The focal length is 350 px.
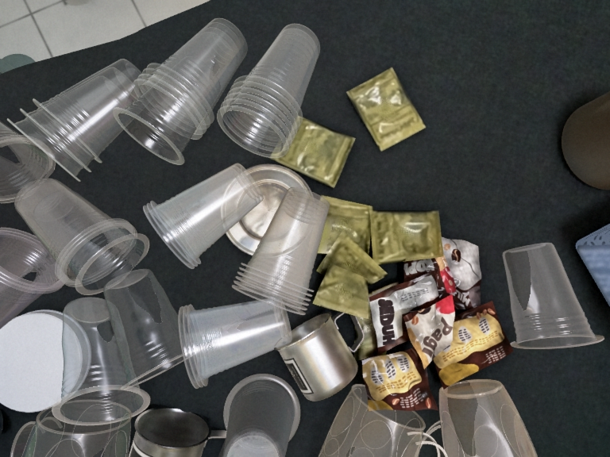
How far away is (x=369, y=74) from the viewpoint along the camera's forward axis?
0.36m

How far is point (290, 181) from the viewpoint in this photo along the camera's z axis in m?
0.34

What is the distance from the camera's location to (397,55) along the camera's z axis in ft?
1.18

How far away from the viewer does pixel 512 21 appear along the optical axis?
0.37 m

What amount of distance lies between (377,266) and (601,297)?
22.9cm

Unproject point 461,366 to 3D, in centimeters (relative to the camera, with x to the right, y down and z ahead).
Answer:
(14.0, 12.3, 31.7)

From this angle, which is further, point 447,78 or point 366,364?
point 447,78

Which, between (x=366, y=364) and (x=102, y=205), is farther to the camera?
(x=102, y=205)

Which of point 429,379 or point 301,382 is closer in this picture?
point 301,382

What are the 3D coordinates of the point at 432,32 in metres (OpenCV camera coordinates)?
(0.131, -0.202, 0.365)

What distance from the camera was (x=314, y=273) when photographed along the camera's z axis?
1.108ft

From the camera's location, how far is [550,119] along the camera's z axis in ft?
1.18

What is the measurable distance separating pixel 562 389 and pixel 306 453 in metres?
0.25

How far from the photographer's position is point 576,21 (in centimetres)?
37.2

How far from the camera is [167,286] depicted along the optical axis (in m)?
0.33

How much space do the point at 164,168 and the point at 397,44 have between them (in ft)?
0.87
